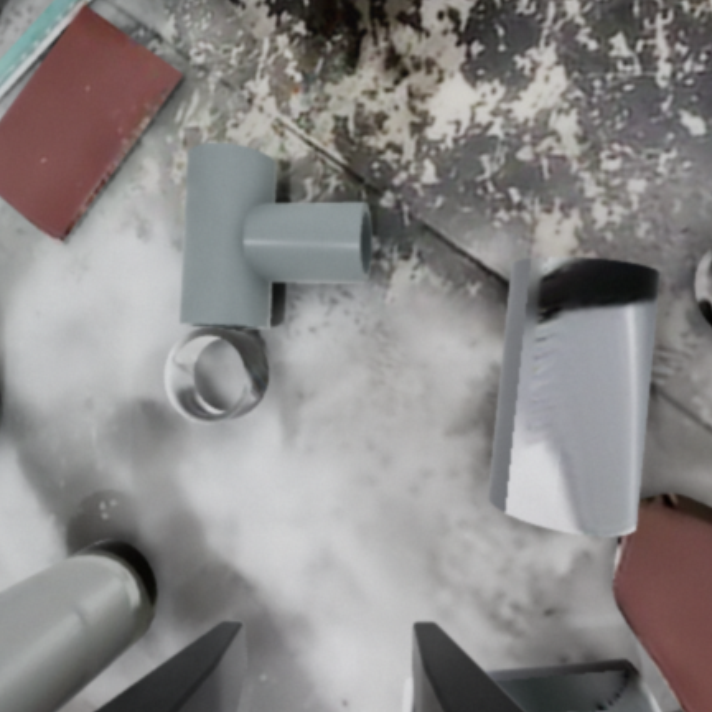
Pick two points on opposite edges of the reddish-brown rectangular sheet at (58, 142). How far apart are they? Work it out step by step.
Physical span ~ 7.1 cm
Edges: (12, 207), (134, 39)
Span in pixels = sqrt((134 - 12)**2 + (207 - 39)**2) = 208 px
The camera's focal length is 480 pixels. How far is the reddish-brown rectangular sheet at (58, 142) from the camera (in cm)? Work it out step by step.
Depth = focal length * physical span / span in pixels = 480 * 7.1 / 208 = 16.4 cm
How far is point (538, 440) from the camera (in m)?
0.102
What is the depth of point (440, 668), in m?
0.068
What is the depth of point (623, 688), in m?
0.109
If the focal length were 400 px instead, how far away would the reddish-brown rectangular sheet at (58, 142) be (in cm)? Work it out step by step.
Depth = focal length * physical span / span in pixels = 400 * 7.1 / 208 = 13.7 cm
